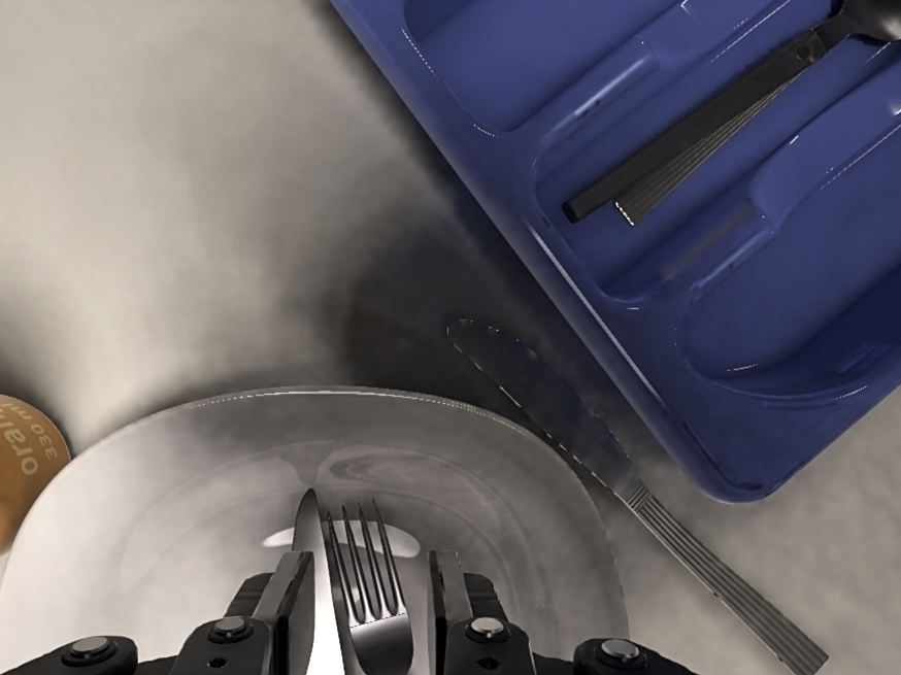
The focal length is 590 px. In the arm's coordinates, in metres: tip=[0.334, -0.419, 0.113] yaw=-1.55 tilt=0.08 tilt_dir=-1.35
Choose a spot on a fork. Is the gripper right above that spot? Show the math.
Fork: pixel (394, 643)
Where the gripper would land: (361, 500)
Offset right in the image ≈ 0.013 m
Offset up in the image ≈ -0.055 m
Image right, in the arm's axes = (cos(yaw), sin(yaw)) = (cos(-1.55), sin(-1.55)) = (0.021, -1.000)
Image up, in the arm's axes = (-sin(yaw), cos(yaw)) = (1.000, 0.021)
Move = offset right × image right + offset up × image up = 0.013 × (0.021, -1.000) + (-0.055) × (1.000, 0.021) = (-0.055, -0.014) m
New position = tip + move = (0.334, -0.419) + (-0.055, -0.014) = (0.279, -0.433) m
Length of the move = √((-0.055)² + (-0.014)²) = 0.057 m
Lined up (within 0.02 m)? 0.057 ≥ 0.02, so no
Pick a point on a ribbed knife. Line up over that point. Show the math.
Ribbed knife: pixel (612, 470)
Where the gripper would land: (361, 500)
Offset right in the image ≈ 0.100 m
Offset up in the image ≈ 0.009 m
Image right, in the arm's axes = (cos(yaw), sin(yaw)) = (cos(-1.55), sin(-1.55)) = (0.021, -1.000)
Image up, in the arm's axes = (-sin(yaw), cos(yaw)) = (1.000, 0.021)
Move = offset right × image right + offset up × image up = 0.100 × (0.021, -1.000) + 0.009 × (1.000, 0.021) = (0.011, -0.100) m
New position = tip + move = (0.334, -0.419) + (0.011, -0.100) = (0.345, -0.519) m
Length of the move = √(0.011² + (-0.100)²) = 0.101 m
Lined up to begin with (within 0.02 m)? 0.101 ≥ 0.02, so no
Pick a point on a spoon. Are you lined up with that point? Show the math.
Spoon: pixel (899, 23)
Where the gripper would land: (361, 500)
Offset right in the image ≈ 0.210 m
Offset up in the image ≈ 0.184 m
Image right, in the arm's axes = (cos(yaw), sin(yaw)) = (cos(-1.55), sin(-1.55)) = (0.021, -1.000)
Image up, in the arm's axes = (-sin(yaw), cos(yaw)) = (1.000, 0.021)
Move = offset right × image right + offset up × image up = 0.210 × (0.021, -1.000) + 0.184 × (1.000, 0.021) = (0.188, -0.206) m
New position = tip + move = (0.334, -0.419) + (0.188, -0.206) = (0.522, -0.625) m
Length of the move = √(0.188² + (-0.206)²) = 0.279 m
Lined up (within 0.02 m)? 0.279 ≥ 0.02, so no
